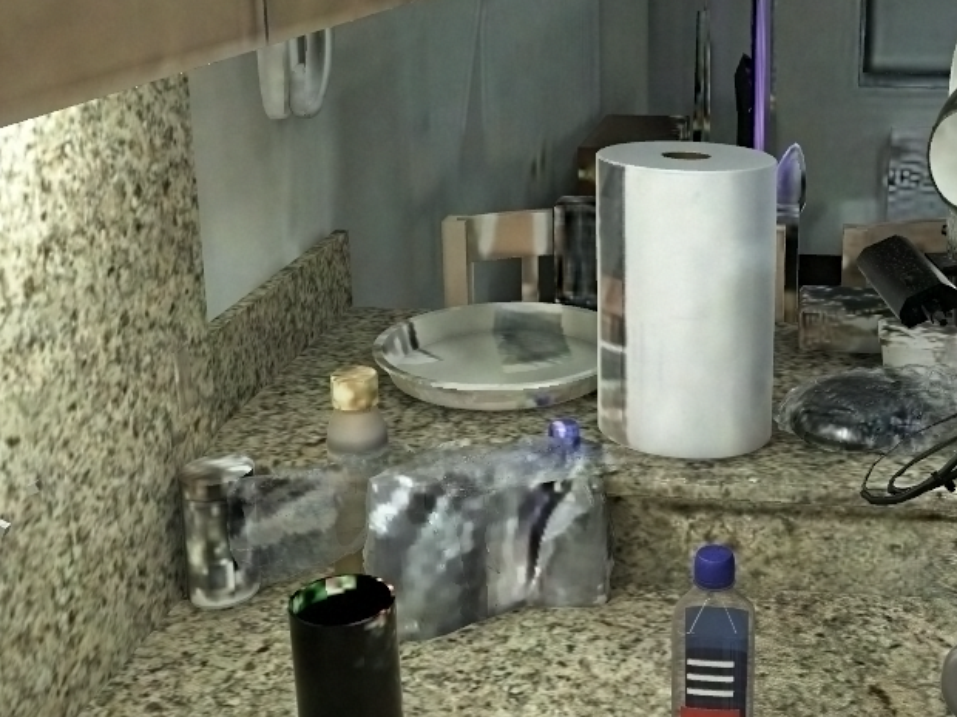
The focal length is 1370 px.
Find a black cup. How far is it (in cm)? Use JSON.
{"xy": [352, 614], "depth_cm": 102.4}
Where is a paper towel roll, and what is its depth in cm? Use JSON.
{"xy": [656, 329], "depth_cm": 130.7}
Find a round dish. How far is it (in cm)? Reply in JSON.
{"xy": [520, 366], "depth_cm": 156.3}
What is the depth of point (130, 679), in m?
1.165
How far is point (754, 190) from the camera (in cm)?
128.3
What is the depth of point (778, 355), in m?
1.620
